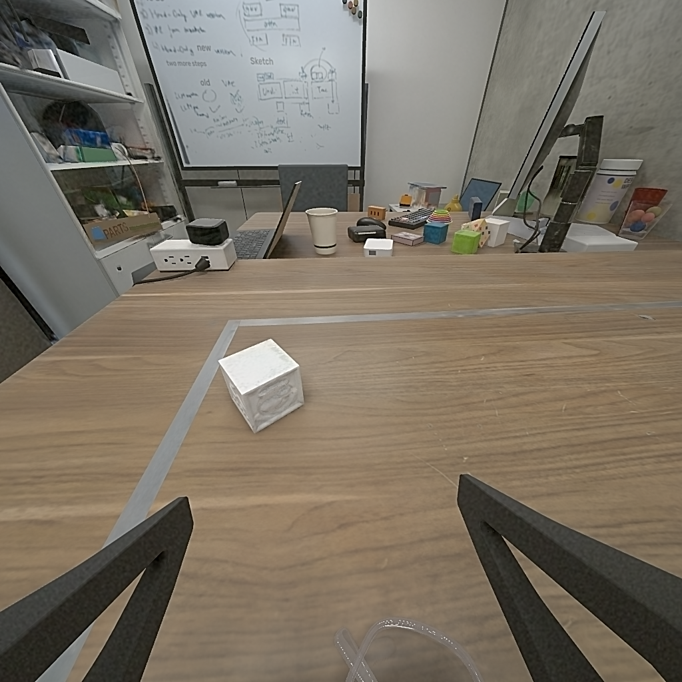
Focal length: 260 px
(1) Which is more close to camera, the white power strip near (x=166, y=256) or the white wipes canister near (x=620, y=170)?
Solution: Looks like the white power strip.
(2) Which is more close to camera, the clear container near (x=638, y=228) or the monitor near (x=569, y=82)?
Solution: Looks like the monitor.
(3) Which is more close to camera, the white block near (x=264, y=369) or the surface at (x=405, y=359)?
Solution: Looks like the white block near (x=264, y=369).
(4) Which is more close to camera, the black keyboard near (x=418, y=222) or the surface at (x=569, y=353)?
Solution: Looks like the surface at (x=569, y=353).
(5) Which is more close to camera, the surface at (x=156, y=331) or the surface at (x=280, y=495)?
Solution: Looks like the surface at (x=280, y=495).
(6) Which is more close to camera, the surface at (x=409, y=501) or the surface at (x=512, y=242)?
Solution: Looks like the surface at (x=409, y=501).
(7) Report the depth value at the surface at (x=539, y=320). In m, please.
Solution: The camera is 0.388 meters from the surface at (x=539, y=320).
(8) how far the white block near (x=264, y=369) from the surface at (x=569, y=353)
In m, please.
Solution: Approximately 0.362 meters.
